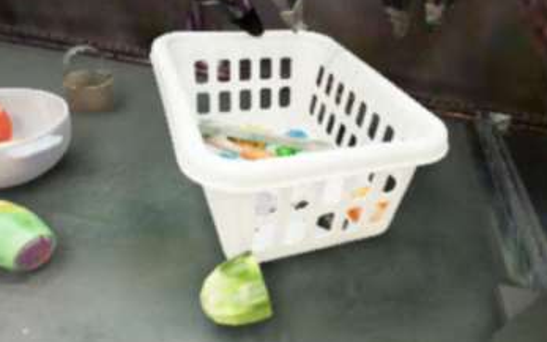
**Question:** For the green toy vegetable located at x=2, y=230 and the metallic cookie cutter located at x=95, y=98, whose distance to the camera is larger?
A) the green toy vegetable
B) the metallic cookie cutter
**Answer:** B

**Question:** Which sits in front relative to the camera, the spot at pixel x=346, y=191 or the spot at pixel x=161, y=229?
A) the spot at pixel x=161, y=229
B) the spot at pixel x=346, y=191
**Answer:** B

**Question:** From the metallic cookie cutter located at x=95, y=98, how far is the green toy vegetable located at x=2, y=230?
A) 13.5 cm
B) 24.3 cm
C) 44.0 cm
**Answer:** B

**Question:** please estimate depth for the white basket located at x=358, y=163
A) 26.7 cm
B) 44.6 cm
**Answer:** A

**Question:** Depth of the spot at pixel x=276, y=265 from the viewer?
A) 56.2 cm
B) 20.0 cm
C) 33.5 cm
D) 94.2 cm
**Answer:** C

**Question:** How far off is the spot at pixel x=207, y=159 from whoever took this picture?
A) 24.9 cm
B) 8.4 cm
C) 4.9 cm
D) 14.5 cm
**Answer:** A

